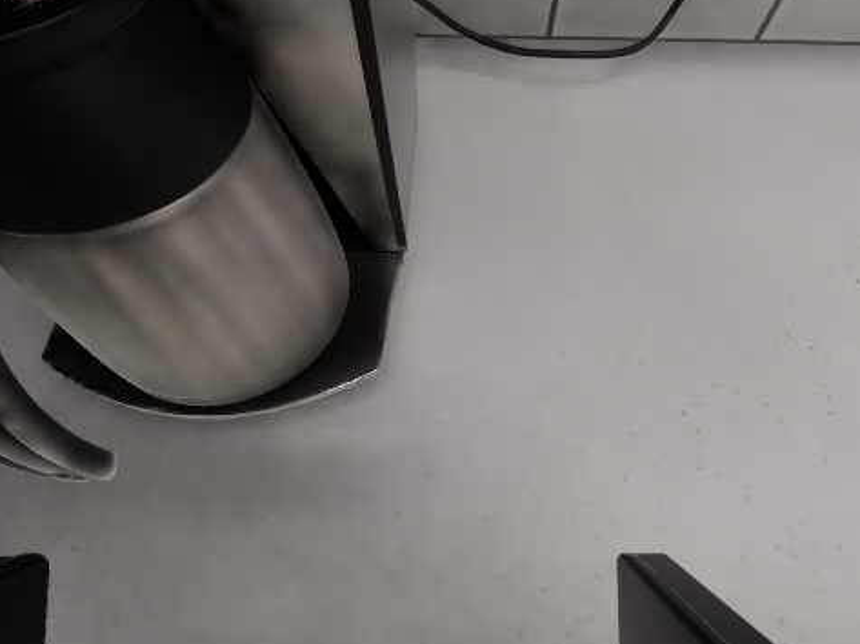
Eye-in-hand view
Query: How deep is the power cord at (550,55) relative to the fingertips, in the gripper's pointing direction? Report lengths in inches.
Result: 11.3 inches
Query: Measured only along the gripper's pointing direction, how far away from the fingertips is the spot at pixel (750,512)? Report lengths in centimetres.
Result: 17.9 centimetres
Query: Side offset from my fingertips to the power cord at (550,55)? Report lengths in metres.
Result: Right: 0.102 metres
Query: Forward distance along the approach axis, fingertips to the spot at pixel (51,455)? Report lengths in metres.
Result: 0.073 metres
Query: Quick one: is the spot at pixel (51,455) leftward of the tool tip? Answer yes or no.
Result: Yes
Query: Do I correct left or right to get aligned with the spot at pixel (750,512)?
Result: Right
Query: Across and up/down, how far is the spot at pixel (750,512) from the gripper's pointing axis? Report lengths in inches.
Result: Right: 7.2 inches, down: 1.6 inches
